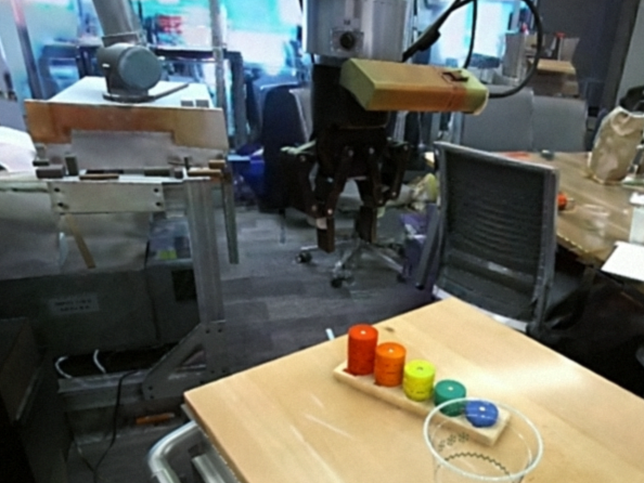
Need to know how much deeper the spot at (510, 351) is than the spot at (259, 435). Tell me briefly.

Around 5.4 in, I think.

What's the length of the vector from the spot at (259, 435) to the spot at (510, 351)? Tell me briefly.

approx 14.2 in

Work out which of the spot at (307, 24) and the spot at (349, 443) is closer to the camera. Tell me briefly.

It looks like the spot at (307, 24) is nearer.

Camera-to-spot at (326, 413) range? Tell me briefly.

22.7 in.

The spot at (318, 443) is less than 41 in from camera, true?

Yes

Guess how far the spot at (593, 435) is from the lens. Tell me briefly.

That's 20.6 in.

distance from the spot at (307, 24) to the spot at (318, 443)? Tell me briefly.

Just about 15.7 in.

